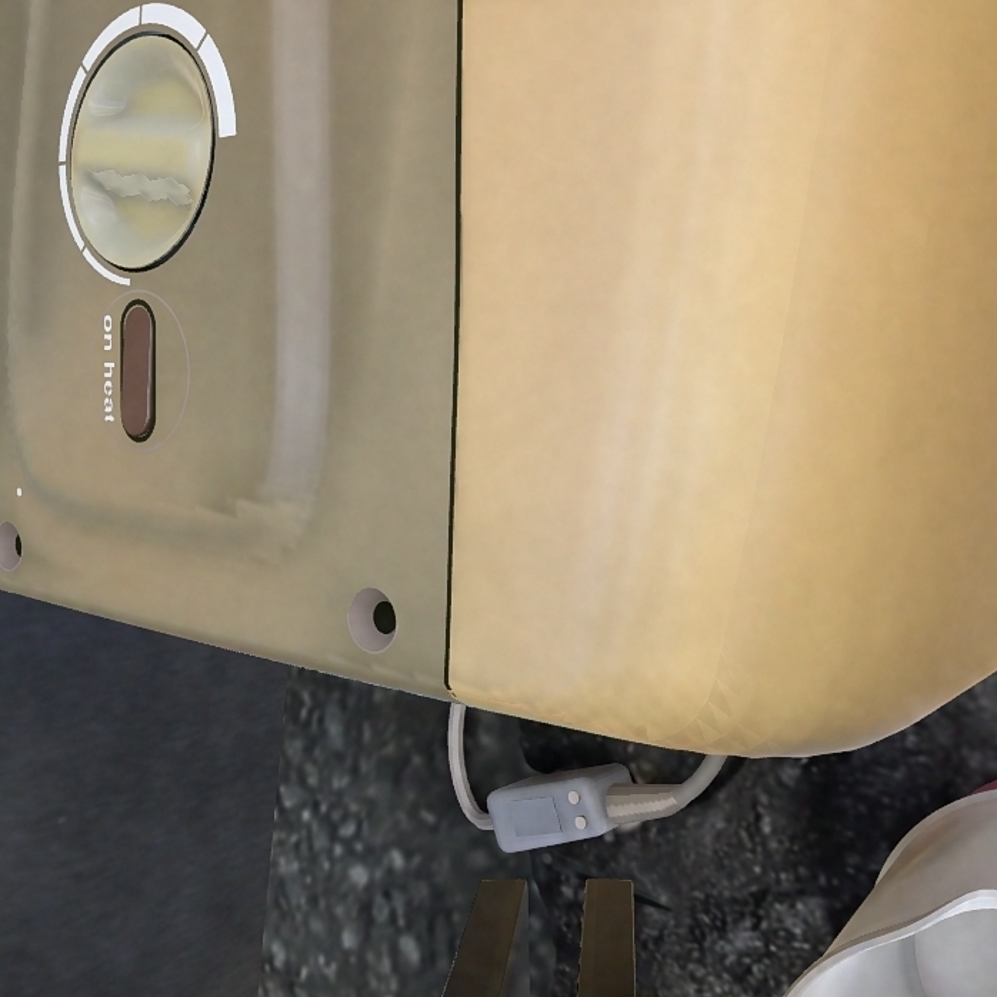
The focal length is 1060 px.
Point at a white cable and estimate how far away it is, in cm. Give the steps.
Position in the image: (597, 789)
Opposite edges: (603, 765), (616, 826)
Apparent size = sqrt((616 - 603)^2 + (826 - 765)^2) = 62 px
Real size ≈ 3.5 cm
Depth = focal length * real size / apparent size = 1060 * 3.5 / 62 = 59.8 cm
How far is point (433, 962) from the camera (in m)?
0.68
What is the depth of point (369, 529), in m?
0.22
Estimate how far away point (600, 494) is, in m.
0.20
